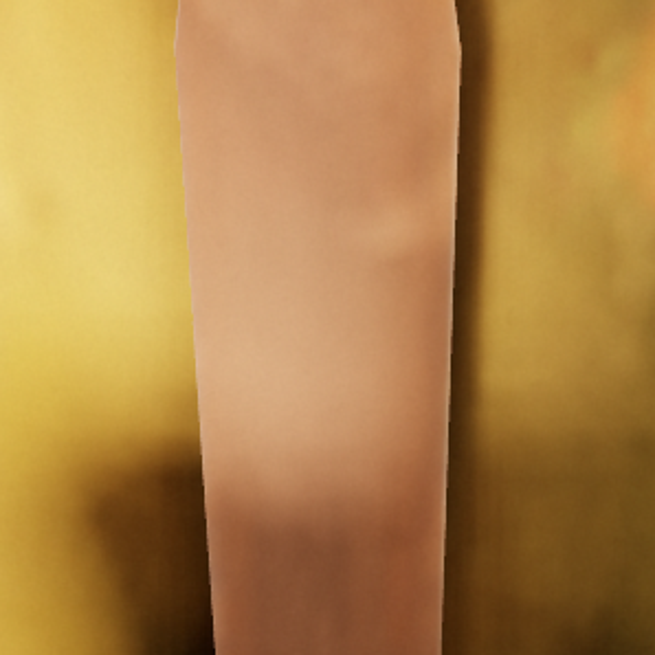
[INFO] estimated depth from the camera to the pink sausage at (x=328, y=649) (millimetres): 89
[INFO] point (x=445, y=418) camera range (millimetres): 89
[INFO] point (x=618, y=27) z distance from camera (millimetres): 87
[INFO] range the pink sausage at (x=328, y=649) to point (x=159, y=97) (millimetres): 43
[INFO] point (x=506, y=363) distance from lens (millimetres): 99
